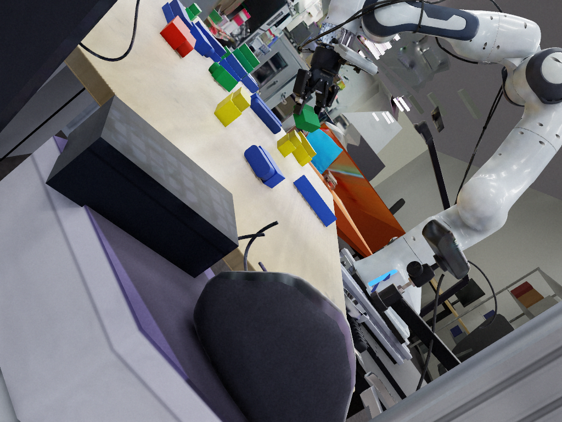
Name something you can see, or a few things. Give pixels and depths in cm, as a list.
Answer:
- black box [105,150]: 29.3 cm
- yellow block [230,104]: 83.6 cm
- red block [172,32]: 87.5 cm
- short blue block [273,171]: 81.7 cm
- green block [308,116]: 120.0 cm

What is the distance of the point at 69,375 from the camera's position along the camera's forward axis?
29.2 cm

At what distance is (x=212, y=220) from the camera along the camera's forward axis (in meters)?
0.357

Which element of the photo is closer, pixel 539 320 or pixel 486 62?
pixel 539 320

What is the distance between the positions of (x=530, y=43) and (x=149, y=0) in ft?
2.785

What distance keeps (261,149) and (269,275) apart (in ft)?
1.765

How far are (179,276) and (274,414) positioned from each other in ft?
0.394

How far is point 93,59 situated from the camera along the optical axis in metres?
0.495

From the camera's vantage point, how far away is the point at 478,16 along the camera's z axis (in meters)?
1.080

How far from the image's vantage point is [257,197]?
728 mm

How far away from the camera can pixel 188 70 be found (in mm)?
890

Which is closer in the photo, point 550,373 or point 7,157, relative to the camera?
point 550,373

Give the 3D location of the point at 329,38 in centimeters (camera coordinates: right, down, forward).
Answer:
(11.5, -41.0, 114.5)

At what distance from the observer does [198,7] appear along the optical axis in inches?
53.61

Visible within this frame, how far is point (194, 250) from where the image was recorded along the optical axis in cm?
36.1

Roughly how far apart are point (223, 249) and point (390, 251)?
873 millimetres

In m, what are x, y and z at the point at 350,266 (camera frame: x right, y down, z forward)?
(0.191, 0.151, 1.317)

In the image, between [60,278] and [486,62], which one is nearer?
[60,278]
